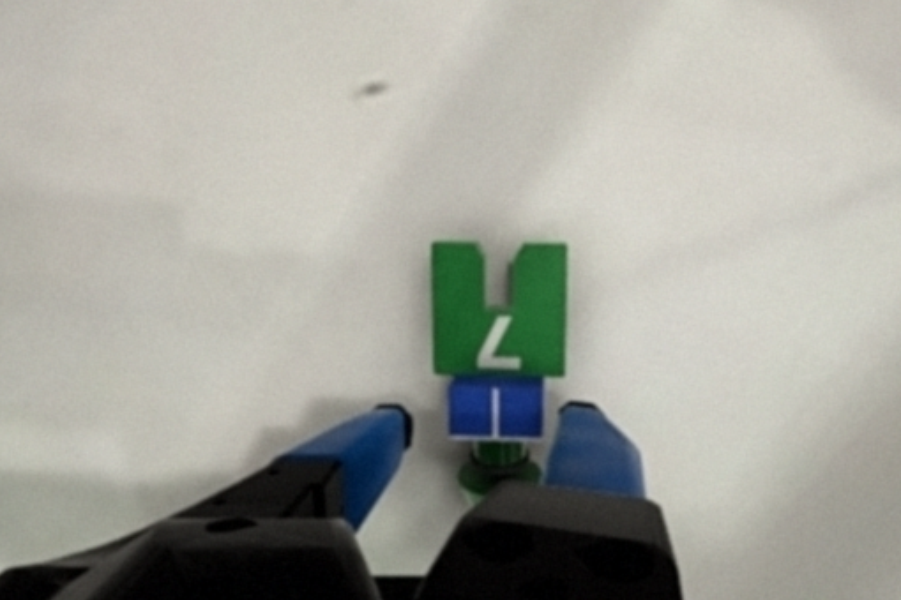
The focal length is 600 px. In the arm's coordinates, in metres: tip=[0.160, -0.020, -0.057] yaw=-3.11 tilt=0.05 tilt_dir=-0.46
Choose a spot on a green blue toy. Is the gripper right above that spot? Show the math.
Green blue toy: pixel (530, 334)
Going straight down, the gripper lands at: (484, 406)
Offset right in the image ≈ 0.009 m
Offset up in the image ≈ 0.015 m
Image right, in the arm's axes = (cos(yaw), sin(yaw)) = (cos(-3.11), sin(-3.11)) = (-1.000, -0.032)
Image up, in the arm's axes = (-sin(yaw), cos(yaw)) = (0.032, -1.000)
Move = offset right · image right + offset up · image up = 0.009 · (-1.000, -0.032) + 0.015 · (0.032, -1.000) = (-0.009, -0.015) m
New position = tip + move = (0.160, -0.020) + (-0.009, -0.015) = (0.151, -0.035) m
Length of the move = √((-0.009)² + (-0.015)²) = 0.017 m
Lined up (within 0.02 m)? 0.017 < 0.02, so yes
